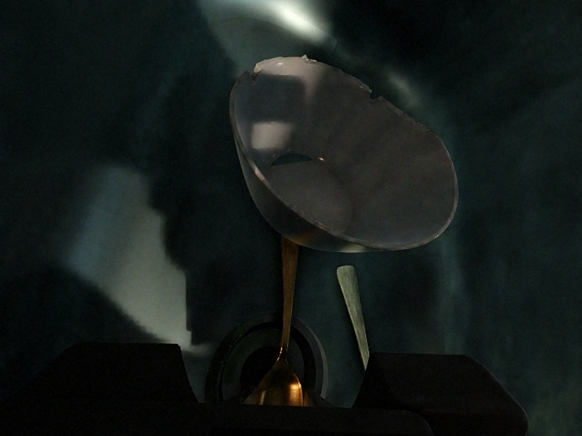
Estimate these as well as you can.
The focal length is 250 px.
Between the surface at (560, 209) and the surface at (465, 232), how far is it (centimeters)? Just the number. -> 6.9
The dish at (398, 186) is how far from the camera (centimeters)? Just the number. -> 20.9
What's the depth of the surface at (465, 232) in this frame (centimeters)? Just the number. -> 24.8
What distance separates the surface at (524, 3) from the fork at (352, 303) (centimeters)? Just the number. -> 30.7
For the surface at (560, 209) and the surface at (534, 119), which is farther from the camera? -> surface at (534, 119)
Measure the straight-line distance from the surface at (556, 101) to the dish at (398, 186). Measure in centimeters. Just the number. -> 15.6
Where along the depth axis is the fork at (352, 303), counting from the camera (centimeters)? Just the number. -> 21.6
